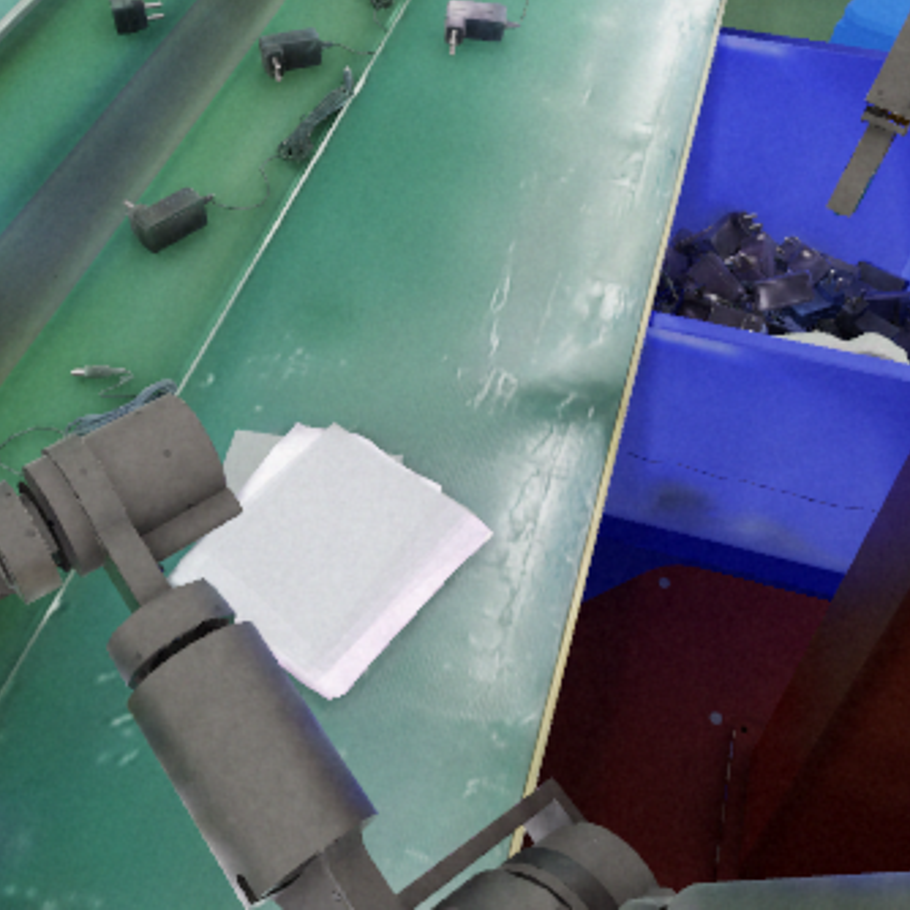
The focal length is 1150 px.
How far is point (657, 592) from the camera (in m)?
1.217
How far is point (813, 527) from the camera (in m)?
1.202
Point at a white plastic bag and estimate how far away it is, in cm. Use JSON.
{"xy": [341, 508], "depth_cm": 80.0}
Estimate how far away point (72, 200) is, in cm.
107.9
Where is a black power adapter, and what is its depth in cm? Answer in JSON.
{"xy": [145, 227], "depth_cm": 100.2}
